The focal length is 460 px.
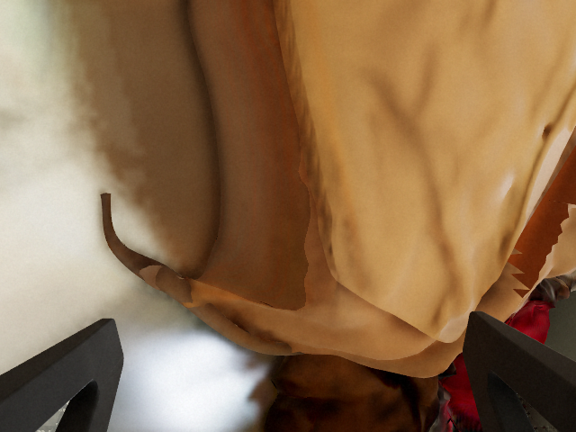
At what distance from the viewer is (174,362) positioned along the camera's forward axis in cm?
25.2

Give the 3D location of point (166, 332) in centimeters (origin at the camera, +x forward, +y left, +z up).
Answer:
(24.2, 6.3, -6.1)

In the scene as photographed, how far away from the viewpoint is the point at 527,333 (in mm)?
403

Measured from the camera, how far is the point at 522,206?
0.19 metres

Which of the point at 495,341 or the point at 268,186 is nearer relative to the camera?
the point at 495,341

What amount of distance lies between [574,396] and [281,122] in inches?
3.96

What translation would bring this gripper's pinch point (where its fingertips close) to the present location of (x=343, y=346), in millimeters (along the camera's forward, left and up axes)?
(60, -20, -20)

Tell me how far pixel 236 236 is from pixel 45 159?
0.271ft

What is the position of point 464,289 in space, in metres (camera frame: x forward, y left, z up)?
(0.169, -0.066, -0.027)

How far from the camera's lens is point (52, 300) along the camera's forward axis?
0.20 metres

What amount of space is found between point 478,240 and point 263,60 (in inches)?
4.00

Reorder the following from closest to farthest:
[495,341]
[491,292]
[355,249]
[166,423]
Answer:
[495,341] < [355,249] < [491,292] < [166,423]

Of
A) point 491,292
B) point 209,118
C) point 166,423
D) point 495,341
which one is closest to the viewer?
point 495,341

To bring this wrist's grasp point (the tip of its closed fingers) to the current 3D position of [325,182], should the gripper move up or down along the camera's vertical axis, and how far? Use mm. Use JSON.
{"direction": "up", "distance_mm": 38}

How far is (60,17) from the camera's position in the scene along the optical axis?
167 mm

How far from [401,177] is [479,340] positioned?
0.168 ft

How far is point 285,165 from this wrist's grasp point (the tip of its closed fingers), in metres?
0.05

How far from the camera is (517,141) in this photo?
0.17 m

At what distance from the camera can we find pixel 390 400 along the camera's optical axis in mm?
320

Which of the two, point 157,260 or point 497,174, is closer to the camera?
point 497,174

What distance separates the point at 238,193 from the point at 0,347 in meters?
0.11

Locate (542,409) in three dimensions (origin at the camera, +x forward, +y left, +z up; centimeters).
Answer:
(8.0, -4.5, -3.4)

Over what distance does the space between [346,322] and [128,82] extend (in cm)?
12.9

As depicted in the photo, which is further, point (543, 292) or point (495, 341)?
point (543, 292)

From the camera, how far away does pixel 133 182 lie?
0.671 ft

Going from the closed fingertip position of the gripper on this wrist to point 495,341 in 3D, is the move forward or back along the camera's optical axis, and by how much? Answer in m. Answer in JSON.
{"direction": "back", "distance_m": 0.019}

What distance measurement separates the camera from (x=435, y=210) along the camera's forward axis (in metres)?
0.15
